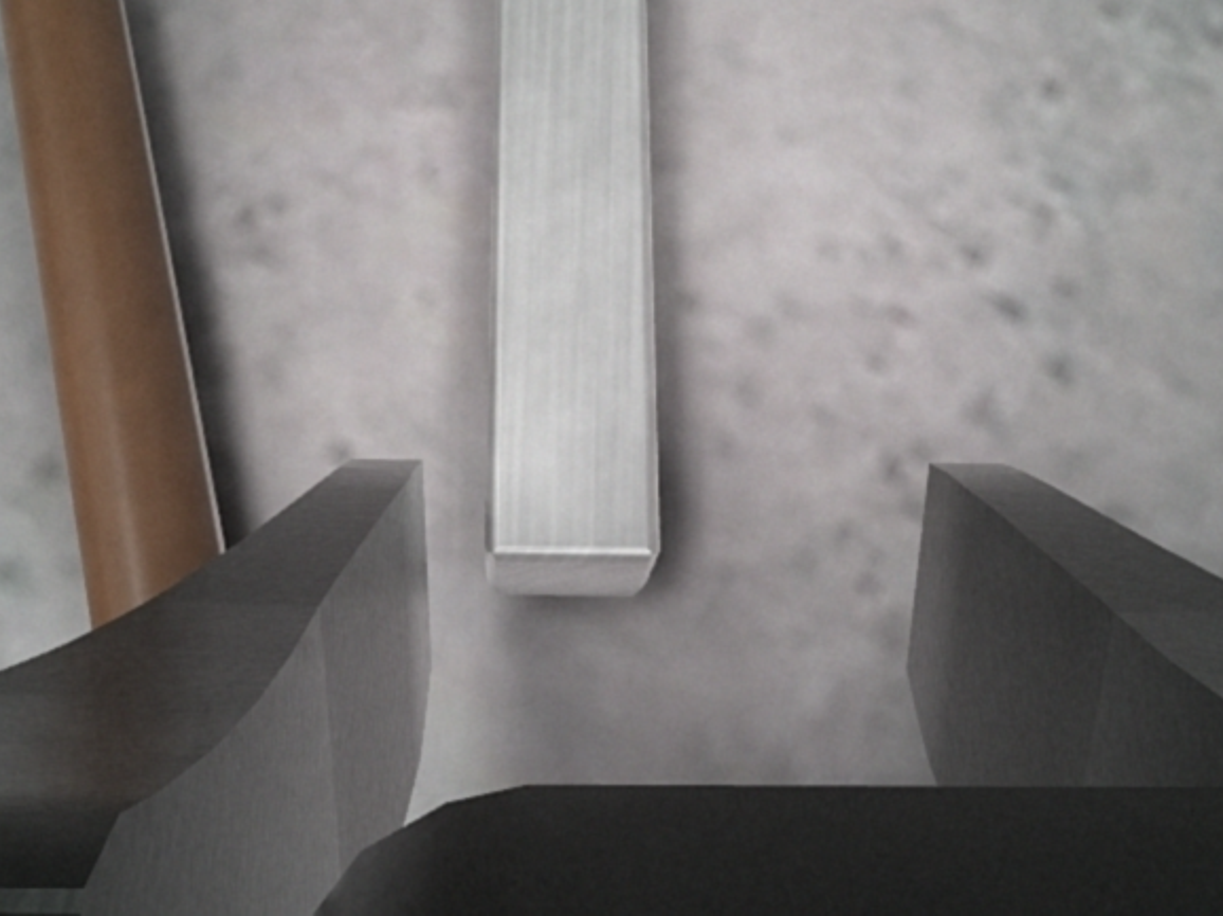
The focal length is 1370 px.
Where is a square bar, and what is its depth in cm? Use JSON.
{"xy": [557, 367], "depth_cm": 14.6}
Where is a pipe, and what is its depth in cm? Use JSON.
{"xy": [81, 273], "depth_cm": 15.2}
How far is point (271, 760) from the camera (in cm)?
6.8
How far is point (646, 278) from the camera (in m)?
0.151
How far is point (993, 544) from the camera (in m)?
0.098
